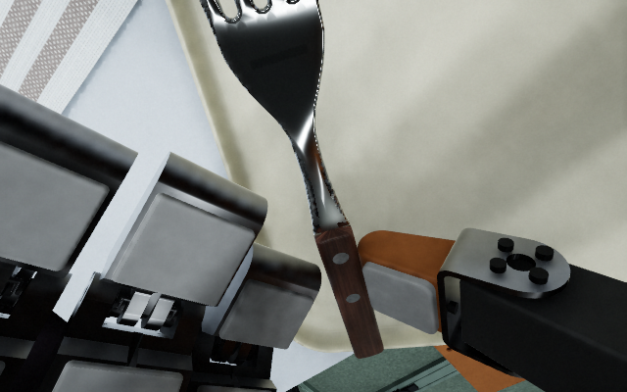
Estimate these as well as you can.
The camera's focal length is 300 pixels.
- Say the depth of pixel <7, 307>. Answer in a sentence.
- As far as I can tell, pixel <7, 307> is 2.9 inches from the camera.
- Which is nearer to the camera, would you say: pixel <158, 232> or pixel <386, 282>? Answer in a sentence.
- Between pixel <158, 232> and pixel <386, 282>, the lens is nearest to pixel <158, 232>.
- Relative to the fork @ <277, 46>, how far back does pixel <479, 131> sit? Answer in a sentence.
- The depth of pixel <479, 131> exceeds that of the fork @ <277, 46> by 3.5 inches.
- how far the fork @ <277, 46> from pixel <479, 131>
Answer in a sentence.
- The direct distance between the fork @ <277, 46> and pixel <479, 131> works out to 5.1 inches.
